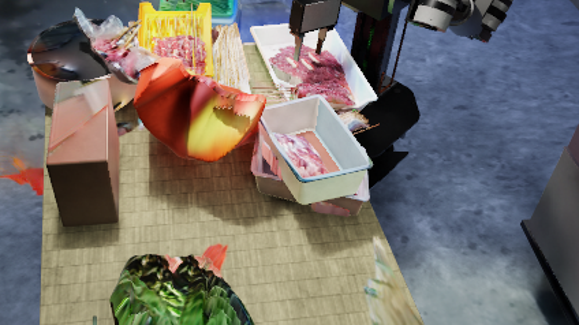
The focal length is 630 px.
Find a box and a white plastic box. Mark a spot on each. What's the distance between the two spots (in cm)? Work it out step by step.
Box: at (83, 153), depth: about 130.1 cm
White plastic box: at (342, 179), depth: about 137.1 cm
Gap in the image plane: about 54.4 cm
Depth gap = 137.1 - 130.1 = 7.0 cm
Straight-line distance = sqrt(gap in the image plane^2 + depth gap^2) = sqrt(54.4^2 + 7.0^2) = 54.8 cm
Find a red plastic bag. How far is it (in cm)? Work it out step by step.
Position in the image: (213, 116)
Edges: (176, 154), (209, 77)
Size in the image = sqrt((209 - 176)^2 + (154 - 77)^2) = 84 px
Actual size: about 19.9 cm
Depth = focal length * actual size / size in the image = 630 * 19.9 / 84 = 149.2 cm
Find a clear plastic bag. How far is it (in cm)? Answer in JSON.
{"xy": [123, 52], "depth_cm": 165.5}
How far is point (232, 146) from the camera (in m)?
1.35
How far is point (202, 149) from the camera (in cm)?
138.5
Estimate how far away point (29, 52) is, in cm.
165.9
